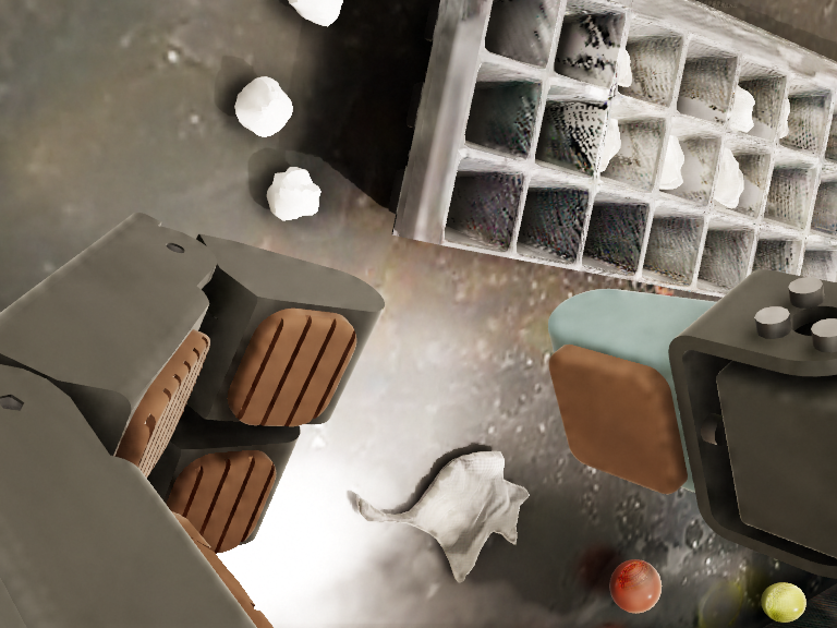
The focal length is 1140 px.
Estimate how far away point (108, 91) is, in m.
0.295
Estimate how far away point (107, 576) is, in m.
0.087
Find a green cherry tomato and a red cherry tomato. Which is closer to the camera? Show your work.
Green cherry tomato: at (776, 601), depth ≈ 48.6 cm
Red cherry tomato: at (640, 586), depth ≈ 42.5 cm
Compare the depths: 42.5 < 48.6
Closer: red cherry tomato
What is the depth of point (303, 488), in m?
0.351
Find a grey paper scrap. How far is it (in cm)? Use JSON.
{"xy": [496, 502], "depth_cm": 38.9}
